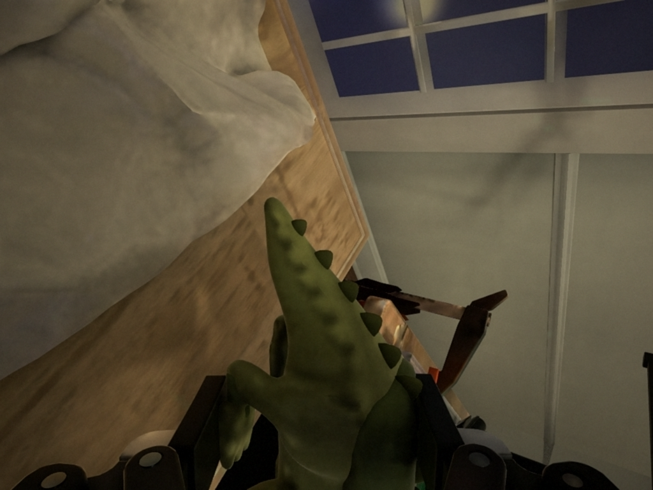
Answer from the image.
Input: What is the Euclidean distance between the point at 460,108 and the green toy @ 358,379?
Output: ~125.5 centimetres
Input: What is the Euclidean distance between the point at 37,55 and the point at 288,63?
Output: ~12.0 centimetres
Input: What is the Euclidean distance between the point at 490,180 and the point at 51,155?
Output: ~141.5 centimetres
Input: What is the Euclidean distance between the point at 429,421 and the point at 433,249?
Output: ~167.7 centimetres
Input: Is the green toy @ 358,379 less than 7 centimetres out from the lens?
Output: no
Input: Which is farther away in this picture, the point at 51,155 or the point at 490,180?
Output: the point at 490,180
